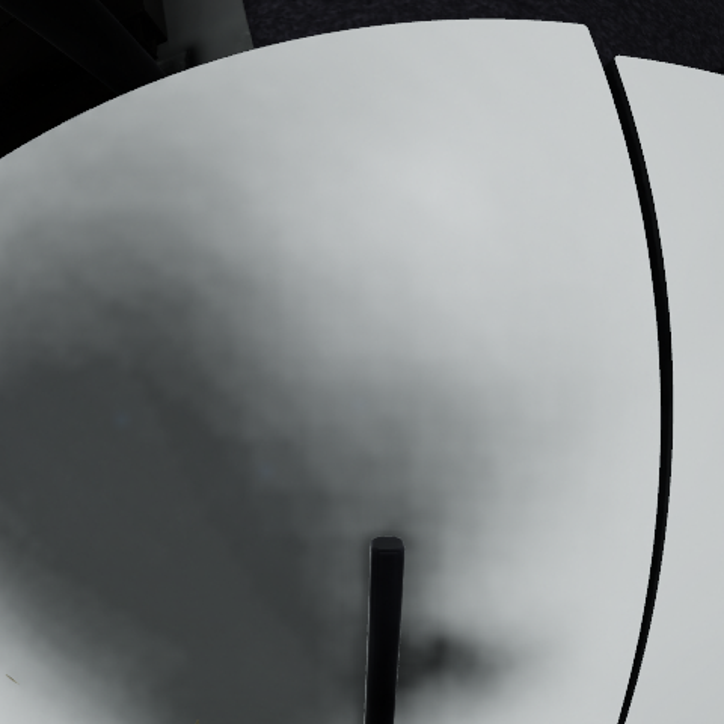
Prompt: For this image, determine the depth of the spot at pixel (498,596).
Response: The distance between the lens and the spot at pixel (498,596) is 12.3 cm.

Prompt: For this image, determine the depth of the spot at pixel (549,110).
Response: The distance between the lens and the spot at pixel (549,110) is 10.5 cm.

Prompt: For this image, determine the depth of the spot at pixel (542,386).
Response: The distance between the lens and the spot at pixel (542,386) is 11.4 cm.

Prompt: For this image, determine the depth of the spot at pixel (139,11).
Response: The distance between the lens and the spot at pixel (139,11) is 39.8 cm.

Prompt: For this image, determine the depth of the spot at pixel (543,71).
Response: The distance between the lens and the spot at pixel (543,71) is 10.3 cm.

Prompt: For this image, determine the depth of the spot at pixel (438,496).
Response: The distance between the lens and the spot at pixel (438,496) is 11.8 cm.

